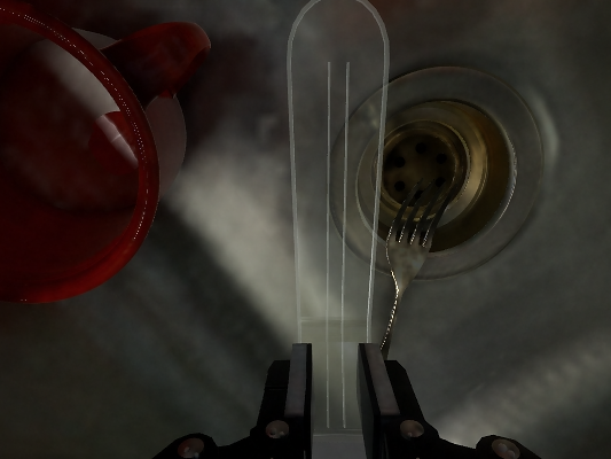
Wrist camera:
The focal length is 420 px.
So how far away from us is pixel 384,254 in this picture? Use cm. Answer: Approximately 23.5 centimetres
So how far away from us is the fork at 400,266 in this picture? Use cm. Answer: Approximately 23.1 centimetres
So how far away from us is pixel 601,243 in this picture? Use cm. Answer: Approximately 23.7 centimetres
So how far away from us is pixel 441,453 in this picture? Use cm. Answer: Approximately 8.9 centimetres
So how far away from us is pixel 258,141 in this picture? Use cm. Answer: Approximately 20.7 centimetres
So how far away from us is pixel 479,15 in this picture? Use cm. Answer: Approximately 19.3 centimetres
